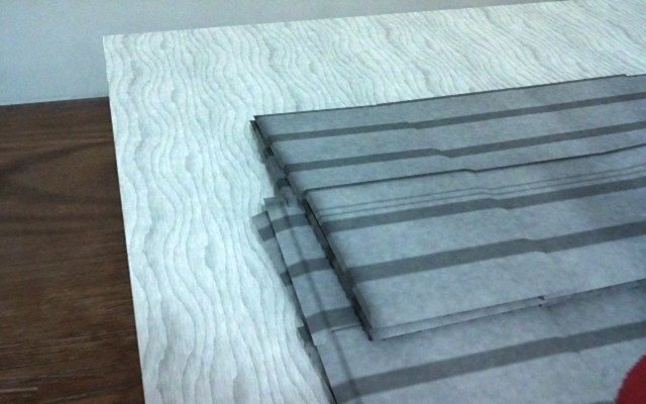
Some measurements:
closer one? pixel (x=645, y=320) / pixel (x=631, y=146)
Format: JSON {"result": "pixel (x=645, y=320)"}
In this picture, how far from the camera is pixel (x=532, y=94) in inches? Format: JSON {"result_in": 13.9}
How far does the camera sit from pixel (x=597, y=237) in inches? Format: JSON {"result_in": 9.9}
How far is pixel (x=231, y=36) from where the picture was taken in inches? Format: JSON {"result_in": 16.3}
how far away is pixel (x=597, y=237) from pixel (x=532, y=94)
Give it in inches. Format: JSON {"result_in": 4.9}
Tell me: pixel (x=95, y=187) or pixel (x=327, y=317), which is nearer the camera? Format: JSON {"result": "pixel (x=327, y=317)"}
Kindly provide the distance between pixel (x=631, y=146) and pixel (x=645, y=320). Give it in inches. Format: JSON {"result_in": 4.1}
